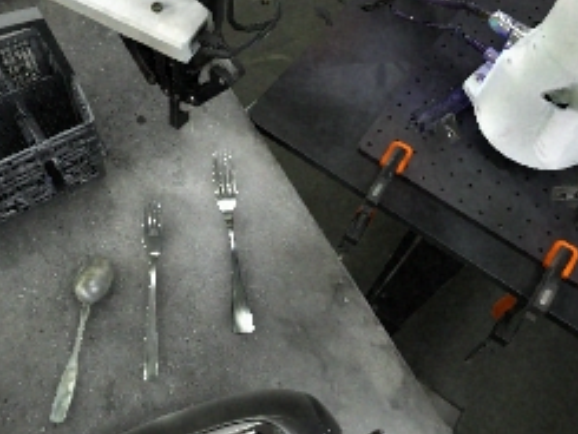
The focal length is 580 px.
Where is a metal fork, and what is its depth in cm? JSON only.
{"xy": [154, 248], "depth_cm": 64.3}
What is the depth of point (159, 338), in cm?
59.9
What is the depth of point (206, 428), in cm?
39.6
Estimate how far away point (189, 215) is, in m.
0.669
